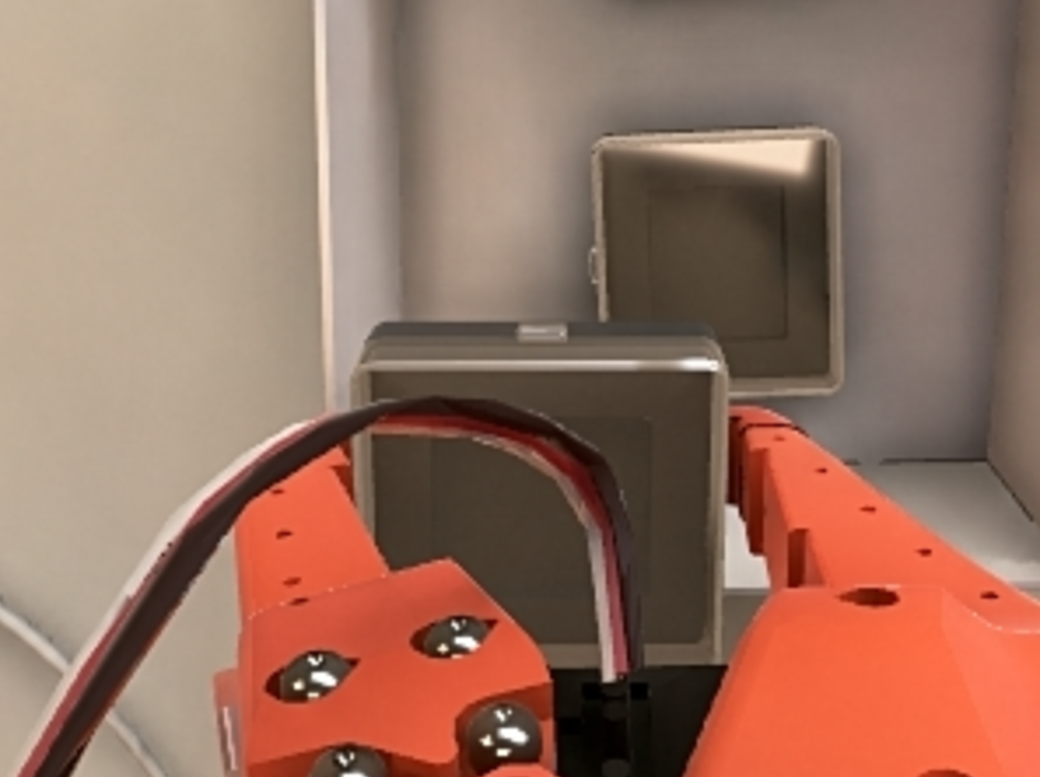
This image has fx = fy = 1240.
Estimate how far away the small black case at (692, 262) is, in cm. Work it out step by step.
Physical size ≈ 4.2 cm
Edge pixels: (592, 265), (839, 259)
Apparent size = √((839 - 592)² + (265 - 259)²) = 247 px
Depth = focal length × physical size / apparent size = 1240 × 4.2 / 247 = 21.1 cm
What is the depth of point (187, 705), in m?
0.244
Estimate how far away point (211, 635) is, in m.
0.242
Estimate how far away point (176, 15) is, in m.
0.224
